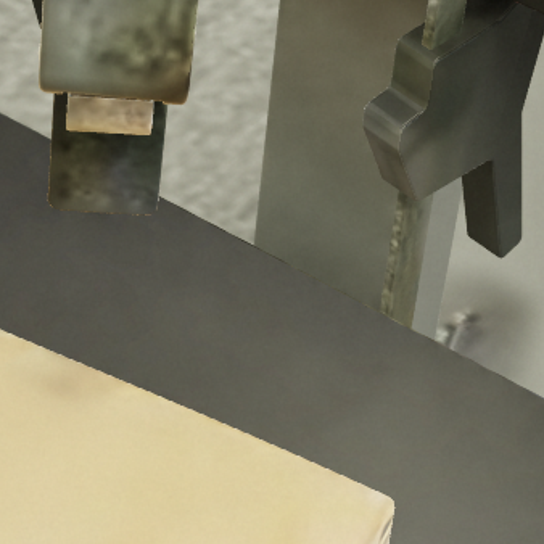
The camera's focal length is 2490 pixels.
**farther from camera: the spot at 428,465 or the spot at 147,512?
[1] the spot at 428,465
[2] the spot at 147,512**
1

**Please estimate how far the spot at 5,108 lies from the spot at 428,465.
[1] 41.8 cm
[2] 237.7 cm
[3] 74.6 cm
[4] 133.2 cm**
4

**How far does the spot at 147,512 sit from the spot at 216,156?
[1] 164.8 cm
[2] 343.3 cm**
1

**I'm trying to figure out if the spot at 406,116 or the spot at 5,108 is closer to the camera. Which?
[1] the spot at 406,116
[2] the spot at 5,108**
1

